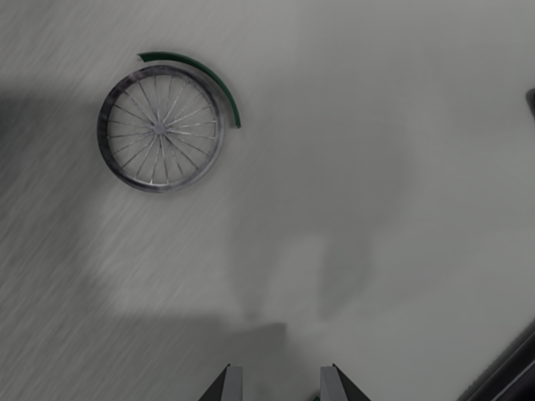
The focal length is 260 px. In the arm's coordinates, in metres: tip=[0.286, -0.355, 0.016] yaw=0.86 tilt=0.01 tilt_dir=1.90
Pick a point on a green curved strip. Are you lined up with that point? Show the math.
Green curved strip: at (172, 56)
Going straight down, the gripper lands at: (276, 340)
Offset right in the image ≈ -0.055 m
Offset up in the image ≈ 0.152 m
Image right, in the arm's axes = (cos(yaw), sin(yaw)) = (cos(0.86), sin(0.86)) = (0.652, 0.758)
Image up, in the arm's axes = (-sin(yaw), cos(yaw)) = (-0.758, 0.652)
Move = offset right × image right + offset up × image up = -0.055 × (0.652, 0.758) + 0.152 × (-0.758, 0.652) = (-0.151, 0.057) m
Goal = tip + move = (0.286, -0.355) + (-0.151, 0.057) = (0.135, -0.298) m
Distance to move = √((-0.151)² + 0.057²) = 0.161 m
Lined up (within 0.02 m)? 0.161 ≥ 0.02, so no
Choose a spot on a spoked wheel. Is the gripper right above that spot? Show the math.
Spoked wheel: at (143, 74)
Going straight down, the gripper lands at: (276, 340)
Offset right in the image ≈ -0.070 m
Offset up in the image ≈ 0.142 m
Image right, in the arm's axes = (cos(yaw), sin(yaw)) = (cos(0.86), sin(0.86)) = (0.652, 0.758)
Image up, in the arm's axes = (-sin(yaw), cos(yaw)) = (-0.758, 0.652)
Move = offset right × image right + offset up × image up = -0.070 × (0.652, 0.758) + 0.142 × (-0.758, 0.652) = (-0.153, 0.040) m
Goal = tip + move = (0.286, -0.355) + (-0.153, 0.040) = (0.133, -0.315) m
Distance to move = √((-0.153)² + 0.040²) = 0.158 m
Lined up (within 0.02 m)? 0.158 ≥ 0.02, so no
